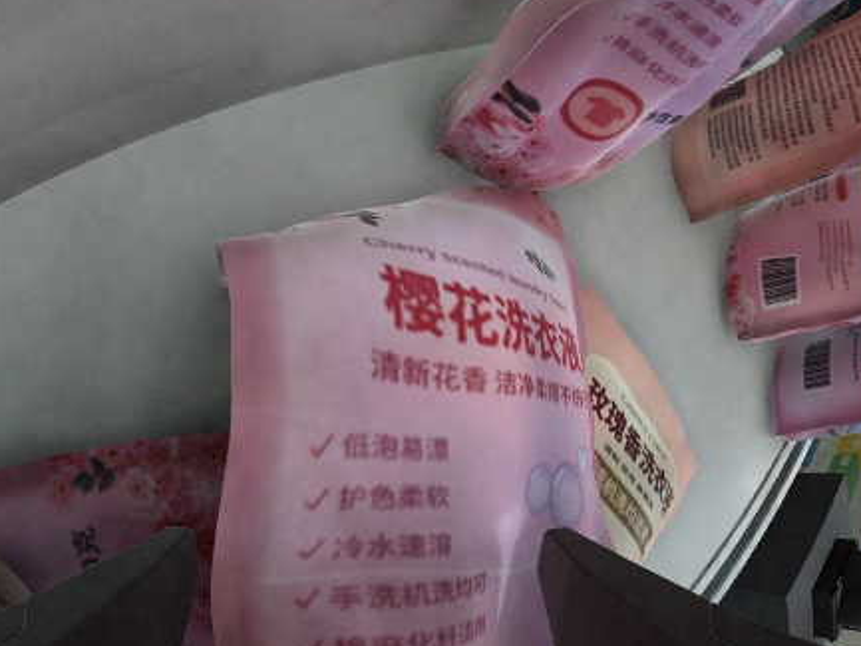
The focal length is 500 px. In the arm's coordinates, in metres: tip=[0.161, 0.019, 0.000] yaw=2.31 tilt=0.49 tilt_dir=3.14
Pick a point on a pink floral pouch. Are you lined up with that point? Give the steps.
Pink floral pouch: pixel (601, 82)
Going straight down, the gripper lands at: (336, 535)
Gap right in the image ≈ 0.066 m
Gap up in the image ≈ 0.112 m
Image right, in the arm's axes = (cos(yaw), sin(yaw)) = (cos(2.31), sin(2.31)) = (-0.674, 0.739)
Image up, in the arm's axes = (-sin(yaw), cos(yaw)) = (-0.739, -0.674)
Move = gap right × image right + gap up × image up = 0.066 × (-0.674, 0.739) + 0.112 × (-0.739, -0.674) = (-0.127, -0.027) m
New position = tip + move = (0.161, 0.019) + (-0.127, -0.027) = (0.034, -0.008) m
Length of the move = √((-0.127)² + (-0.027)²) = 0.130 m
Lined up (within 0.02 m)? 0.130 ≥ 0.02, so no
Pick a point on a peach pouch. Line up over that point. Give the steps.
Peach pouch: pixel (625, 424)
Going straight down, the gripper lands at: (336, 535)
Gap right in the image ≈ 0.110 m
Gap up in the image ≈ 0.019 m
Image right, in the arm's axes = (cos(yaw), sin(yaw)) = (cos(2.31), sin(2.31)) = (-0.674, 0.739)
Image up, in the arm's axes = (-sin(yaw), cos(yaw)) = (-0.739, -0.674)
Move = gap right × image right + gap up × image up = 0.110 × (-0.674, 0.739) + 0.019 × (-0.739, -0.674) = (-0.088, 0.068) m
New position = tip + move = (0.161, 0.019) + (-0.088, 0.068) = (0.073, 0.087) m
Length of the move = √((-0.088)² + 0.068²) = 0.111 m
Lined up to begin with (within 0.02 m)? 0.111 ≥ 0.02, so no
